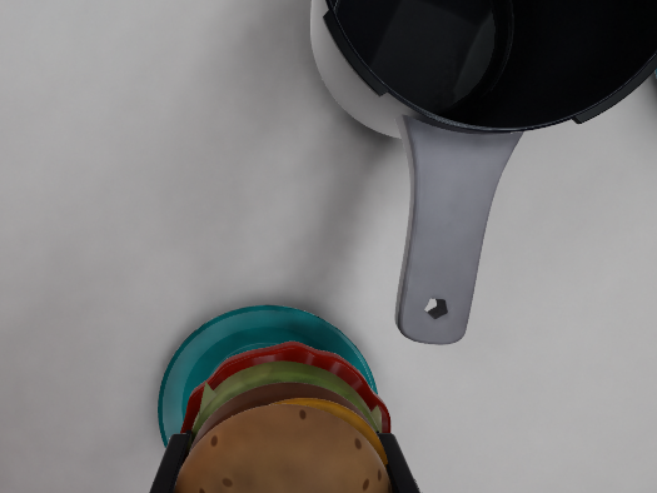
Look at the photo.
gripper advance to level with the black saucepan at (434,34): 6.2 cm
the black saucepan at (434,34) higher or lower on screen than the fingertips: higher
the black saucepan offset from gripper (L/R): right 7.5 cm
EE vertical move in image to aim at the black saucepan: up
